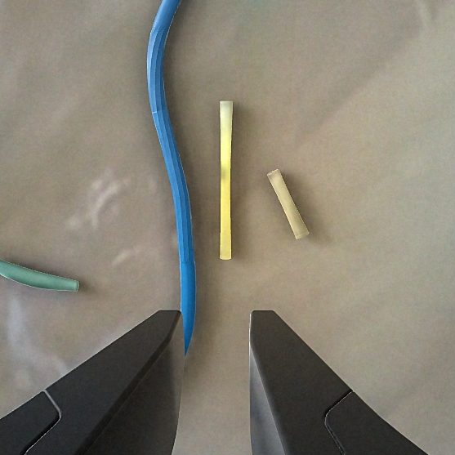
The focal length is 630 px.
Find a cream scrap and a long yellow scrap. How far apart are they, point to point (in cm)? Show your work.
Cream scrap: at (274, 178), depth ≈ 14.3 cm
Long yellow scrap: at (225, 222), depth ≈ 14.5 cm
Difference in the image plane ≈ 1.5 cm
Depth difference = 14.5 - 14.3 = 0.2 cm
Straight-line distance = √(difference in the image plane² + depth difference²) = √(1.5² + 0.2²) = 1.5 cm
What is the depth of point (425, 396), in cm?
15.6
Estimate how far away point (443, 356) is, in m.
0.154
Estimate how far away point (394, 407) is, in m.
0.157
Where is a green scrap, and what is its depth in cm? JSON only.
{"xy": [46, 279], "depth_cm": 14.9}
